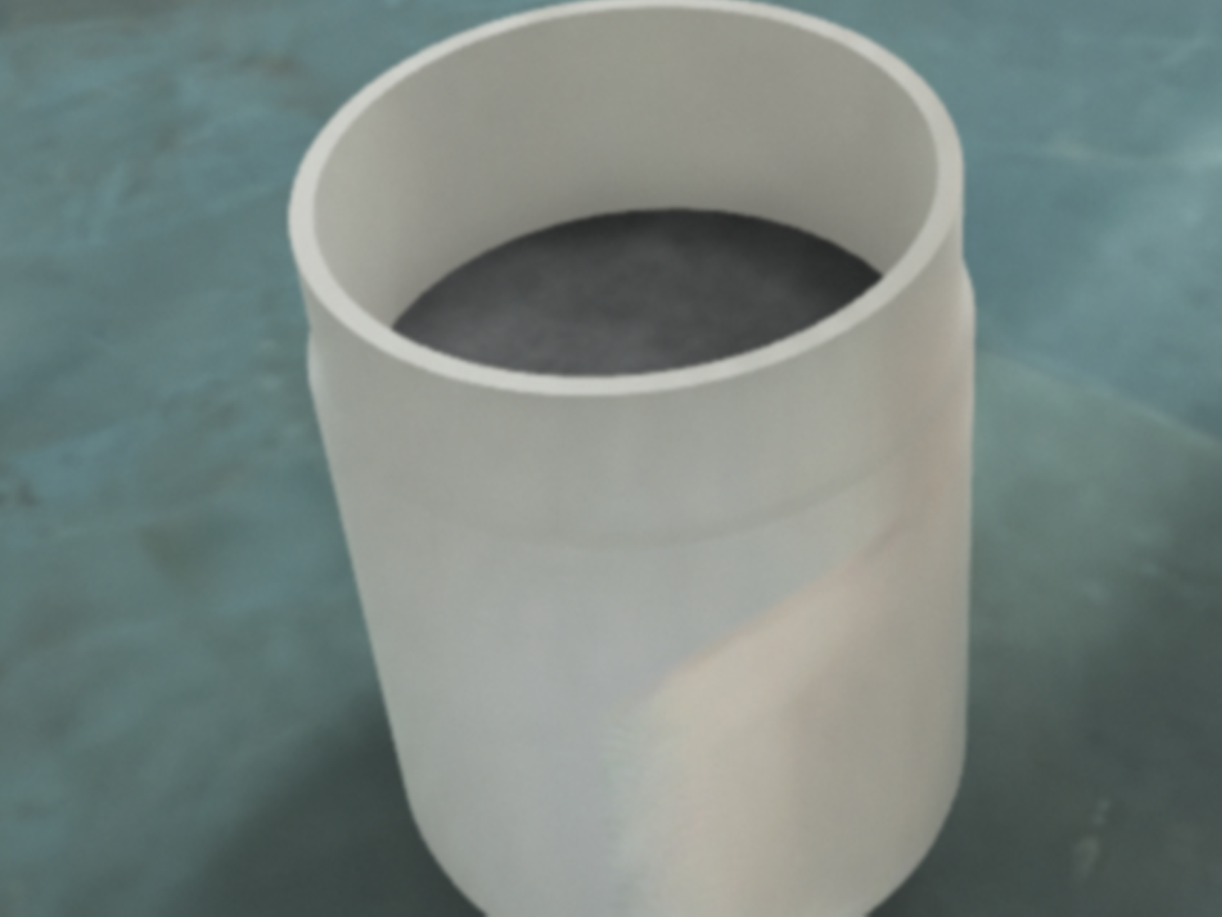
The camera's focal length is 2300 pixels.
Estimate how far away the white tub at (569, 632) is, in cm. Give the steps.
True size ≈ 5.1 cm
Edge pixels: (326, 455), (971, 455)
Apparent size = 971 − 326 = 645 px
Distance from the camera = focal length × true size / apparent size = 2300 × 5.1 / 645 = 18.2 cm
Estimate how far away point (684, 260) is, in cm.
20.9
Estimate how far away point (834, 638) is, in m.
0.18
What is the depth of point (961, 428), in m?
0.18
